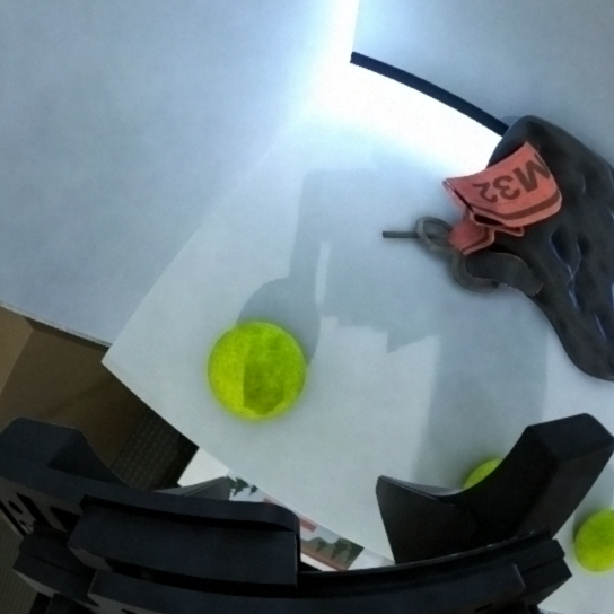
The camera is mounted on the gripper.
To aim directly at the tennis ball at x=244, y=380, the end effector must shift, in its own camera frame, up.
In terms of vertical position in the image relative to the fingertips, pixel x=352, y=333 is further up.
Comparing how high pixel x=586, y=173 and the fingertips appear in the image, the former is higher.
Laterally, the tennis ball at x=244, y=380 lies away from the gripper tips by 33 mm left.
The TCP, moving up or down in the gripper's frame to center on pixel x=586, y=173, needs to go 176 mm up.
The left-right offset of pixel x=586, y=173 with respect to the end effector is 261 mm right.
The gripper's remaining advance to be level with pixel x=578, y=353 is 104 mm.
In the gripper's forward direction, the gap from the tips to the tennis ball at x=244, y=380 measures 52 mm.
